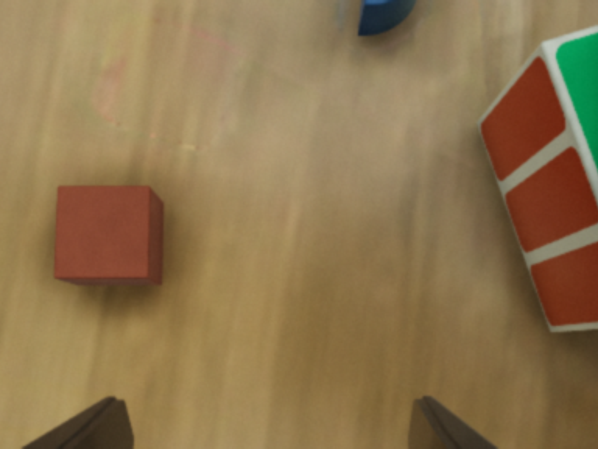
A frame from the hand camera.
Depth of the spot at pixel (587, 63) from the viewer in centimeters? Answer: 19.0
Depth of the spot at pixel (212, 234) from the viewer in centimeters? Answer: 25.3
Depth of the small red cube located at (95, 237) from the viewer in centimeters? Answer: 22.6
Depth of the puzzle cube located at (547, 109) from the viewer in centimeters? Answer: 19.9
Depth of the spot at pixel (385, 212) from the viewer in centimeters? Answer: 25.4
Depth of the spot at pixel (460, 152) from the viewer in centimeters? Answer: 25.7
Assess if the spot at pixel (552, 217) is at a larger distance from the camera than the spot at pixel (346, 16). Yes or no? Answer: no
